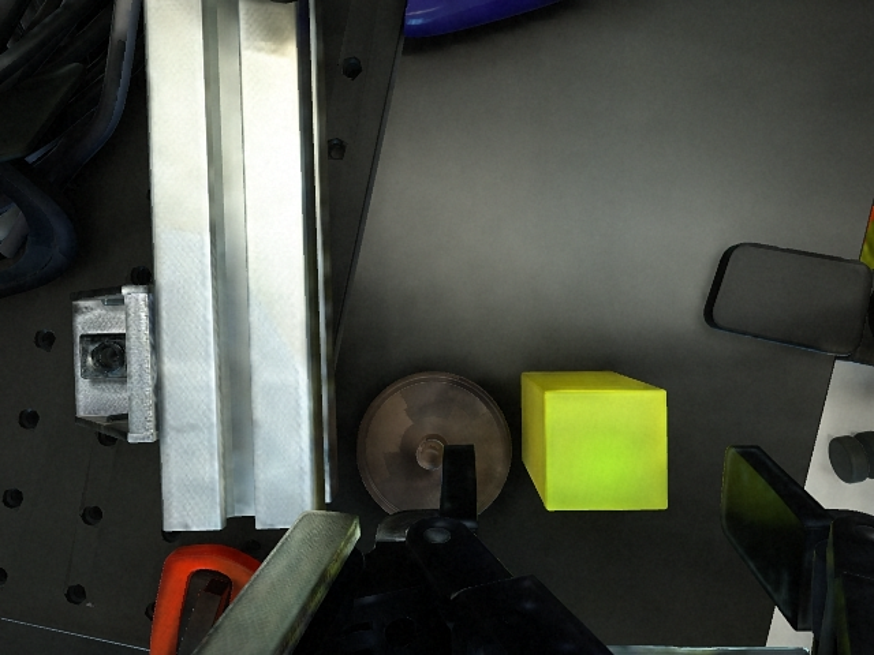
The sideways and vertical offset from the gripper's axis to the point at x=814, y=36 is 8 centimeters right and 11 centimeters up.
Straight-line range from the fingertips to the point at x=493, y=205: 10 centimeters.
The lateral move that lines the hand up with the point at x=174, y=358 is 10 centimeters left.
